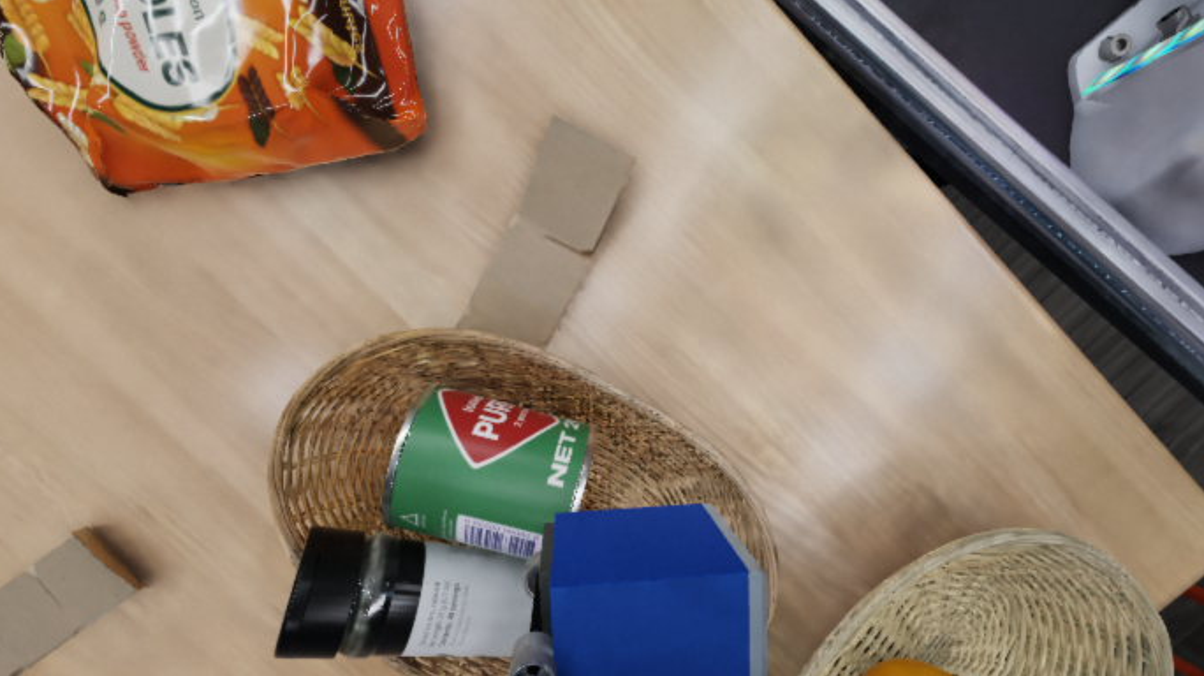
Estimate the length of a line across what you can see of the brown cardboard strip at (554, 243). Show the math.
Actual size ~ 4.3 cm
Opposite edges: (510, 223), (590, 260)
Size in pixels = sqrt((590 - 510)**2 + (260 - 223)**2) = 88 px
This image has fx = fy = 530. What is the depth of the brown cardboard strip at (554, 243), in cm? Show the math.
Distance = focal length * actual size / size in pixels = 530 * 4.3 / 88 = 25.9 cm
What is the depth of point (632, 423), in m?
0.24
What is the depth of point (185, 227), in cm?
26.7
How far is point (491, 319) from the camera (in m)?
0.27
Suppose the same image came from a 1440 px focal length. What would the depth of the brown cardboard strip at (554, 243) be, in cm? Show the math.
Distance = focal length * actual size / size in pixels = 1440 * 4.3 / 88 = 70.4 cm
